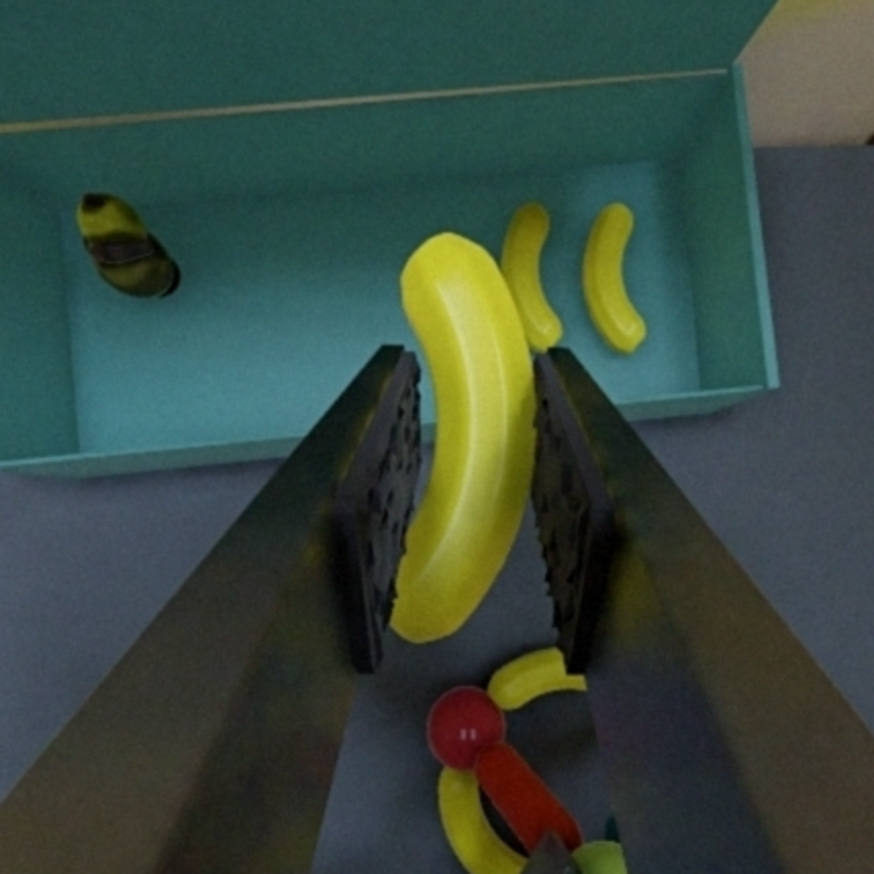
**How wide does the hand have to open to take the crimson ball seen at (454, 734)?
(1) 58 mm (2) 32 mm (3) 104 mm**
2

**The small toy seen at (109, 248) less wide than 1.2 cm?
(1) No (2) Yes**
1

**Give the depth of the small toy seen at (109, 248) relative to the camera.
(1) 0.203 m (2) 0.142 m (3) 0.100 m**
1

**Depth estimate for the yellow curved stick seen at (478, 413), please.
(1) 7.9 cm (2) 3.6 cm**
1

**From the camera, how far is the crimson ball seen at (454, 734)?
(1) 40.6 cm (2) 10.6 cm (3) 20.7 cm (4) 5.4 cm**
3

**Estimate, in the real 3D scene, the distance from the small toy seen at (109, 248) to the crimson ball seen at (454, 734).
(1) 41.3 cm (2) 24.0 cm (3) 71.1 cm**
2

